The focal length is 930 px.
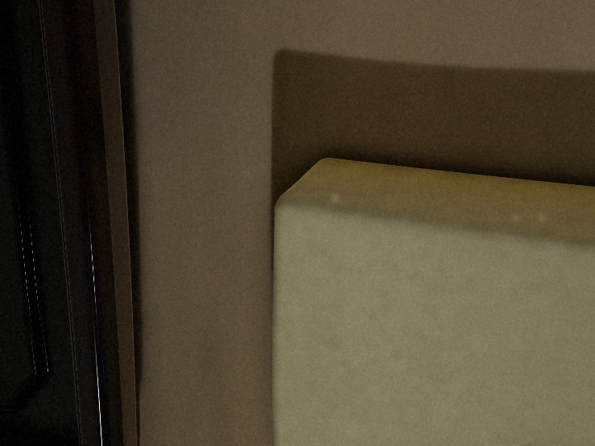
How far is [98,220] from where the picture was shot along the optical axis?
137mm

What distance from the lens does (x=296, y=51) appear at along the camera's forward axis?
16.2 centimetres

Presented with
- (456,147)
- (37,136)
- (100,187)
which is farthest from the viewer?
(37,136)

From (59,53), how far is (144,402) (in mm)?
100

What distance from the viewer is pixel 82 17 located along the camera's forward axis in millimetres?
126

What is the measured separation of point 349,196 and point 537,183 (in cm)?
3.1

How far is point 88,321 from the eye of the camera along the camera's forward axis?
5.63 inches

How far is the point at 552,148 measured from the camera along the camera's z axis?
5.98 inches

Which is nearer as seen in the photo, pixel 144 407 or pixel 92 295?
pixel 92 295

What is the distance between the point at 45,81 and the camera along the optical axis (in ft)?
0.592

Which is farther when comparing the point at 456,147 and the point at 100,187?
the point at 456,147

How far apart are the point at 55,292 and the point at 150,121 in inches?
1.89

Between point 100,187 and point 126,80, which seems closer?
point 100,187

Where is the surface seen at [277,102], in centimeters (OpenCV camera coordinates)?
(-0.4, -2.1, 16.6)

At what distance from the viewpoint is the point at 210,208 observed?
0.590ft

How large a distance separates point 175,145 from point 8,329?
0.207 feet

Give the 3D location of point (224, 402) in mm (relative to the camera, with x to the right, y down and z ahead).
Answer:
(-16, 38, 197)

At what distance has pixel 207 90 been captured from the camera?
170 millimetres

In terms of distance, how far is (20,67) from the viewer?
0.181m

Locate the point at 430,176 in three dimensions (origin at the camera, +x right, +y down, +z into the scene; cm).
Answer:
(2.2, -0.8, 15.5)

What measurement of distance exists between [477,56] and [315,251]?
0.041 m

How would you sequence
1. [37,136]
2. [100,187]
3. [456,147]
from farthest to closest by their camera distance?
[37,136], [456,147], [100,187]

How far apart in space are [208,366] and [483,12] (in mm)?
92
